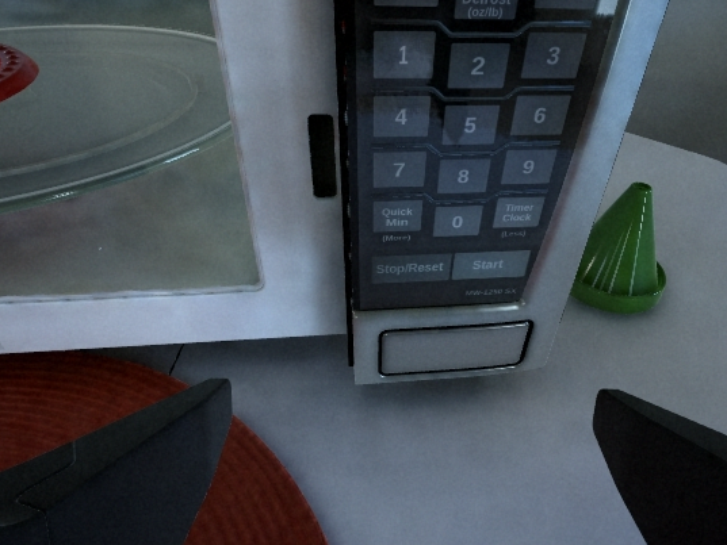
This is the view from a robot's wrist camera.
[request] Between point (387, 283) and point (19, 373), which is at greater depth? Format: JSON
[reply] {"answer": "point (19, 373)"}
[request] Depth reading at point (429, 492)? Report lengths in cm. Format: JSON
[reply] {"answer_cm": 20.1}
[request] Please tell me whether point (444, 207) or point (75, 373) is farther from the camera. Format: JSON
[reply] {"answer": "point (75, 373)"}
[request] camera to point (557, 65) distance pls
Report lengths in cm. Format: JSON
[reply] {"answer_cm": 13.2}
